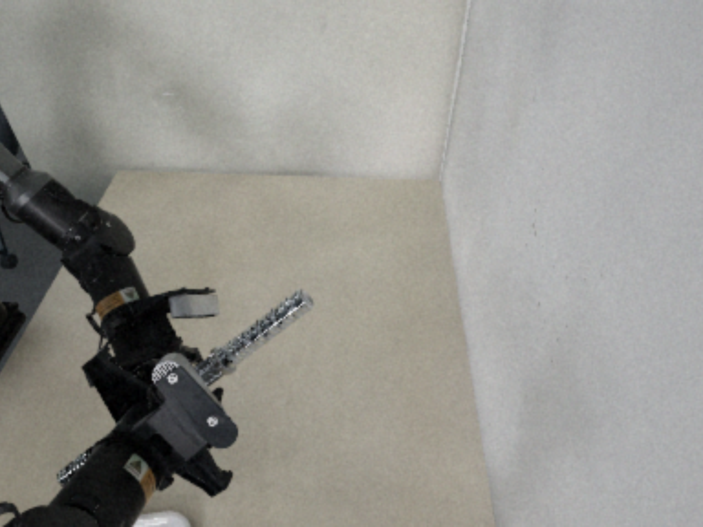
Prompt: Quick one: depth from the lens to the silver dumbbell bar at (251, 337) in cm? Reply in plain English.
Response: About 52.2 cm from the camera.

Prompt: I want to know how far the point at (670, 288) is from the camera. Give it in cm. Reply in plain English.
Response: Roughly 30.8 cm.

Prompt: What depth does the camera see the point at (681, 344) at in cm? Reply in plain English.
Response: Looks like 29.7 cm.

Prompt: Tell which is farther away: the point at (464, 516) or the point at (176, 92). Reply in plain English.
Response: The point at (176, 92), I'd say.

